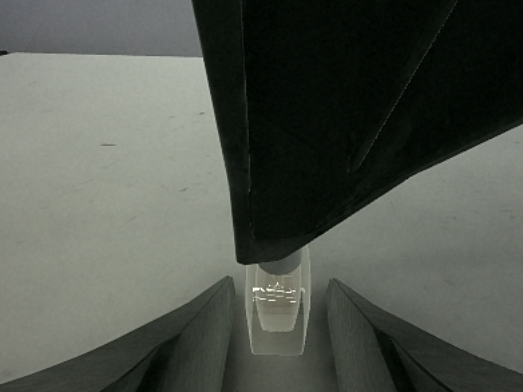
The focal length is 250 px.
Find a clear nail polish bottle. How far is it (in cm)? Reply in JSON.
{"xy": [280, 325], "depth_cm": 7.7}
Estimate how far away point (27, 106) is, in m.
0.277
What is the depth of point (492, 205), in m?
0.161
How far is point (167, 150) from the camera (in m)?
0.207
